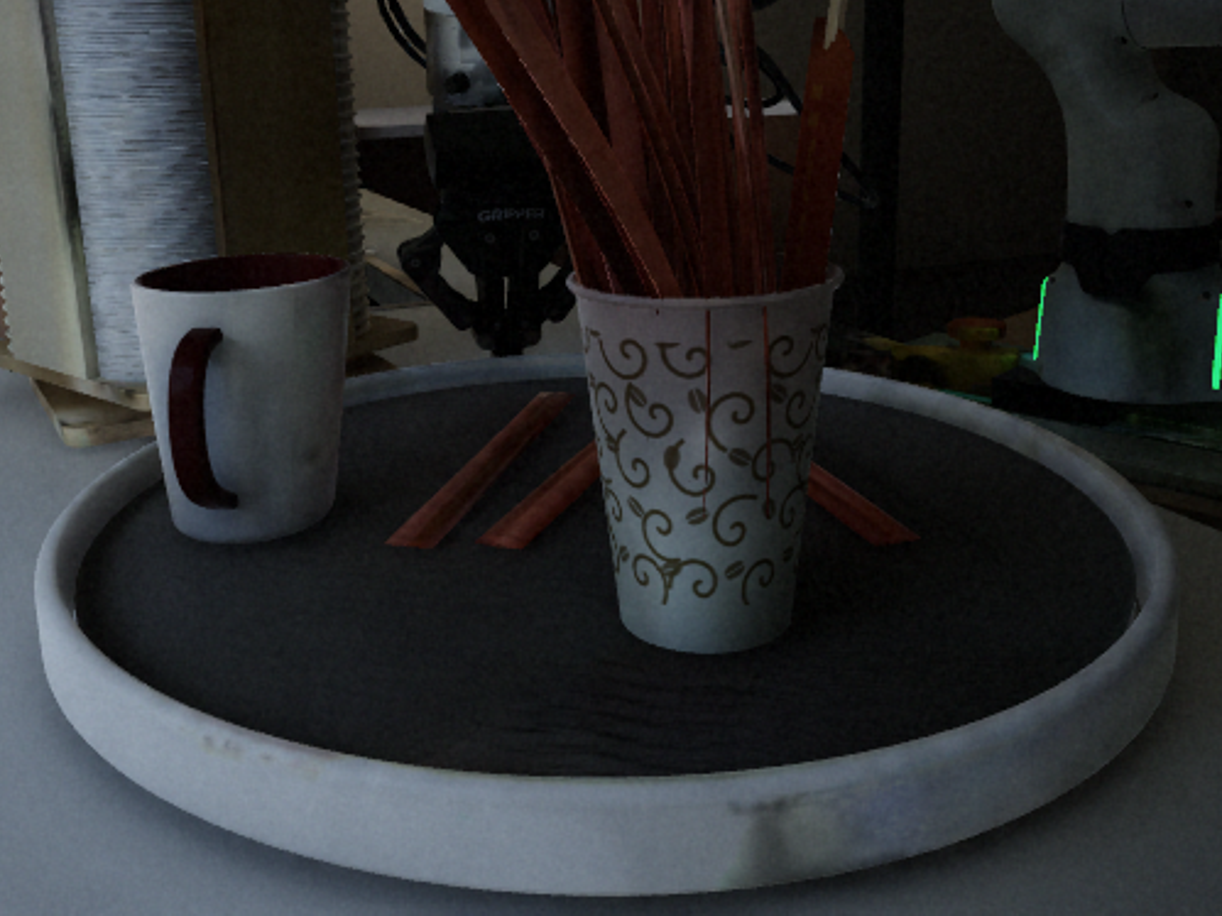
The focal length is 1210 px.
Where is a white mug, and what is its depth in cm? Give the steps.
Position in the image: (206, 346)
Edges: (152, 411), (345, 384)
Span in pixels = √((345 - 152)² + (411 - 384)²) = 195 px
True span ≈ 7.8 cm
Depth = focal length · true span / span in pixels = 1210 · 7.8 / 195 = 48.4 cm
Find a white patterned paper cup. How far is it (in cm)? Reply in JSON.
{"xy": [704, 569], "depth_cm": 38.4}
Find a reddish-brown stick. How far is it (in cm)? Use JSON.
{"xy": [442, 508], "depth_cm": 51.8}
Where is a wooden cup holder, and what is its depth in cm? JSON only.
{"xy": [273, 116], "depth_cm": 72.3}
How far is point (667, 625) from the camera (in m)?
0.396
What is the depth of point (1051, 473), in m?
0.544
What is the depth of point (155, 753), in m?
0.351
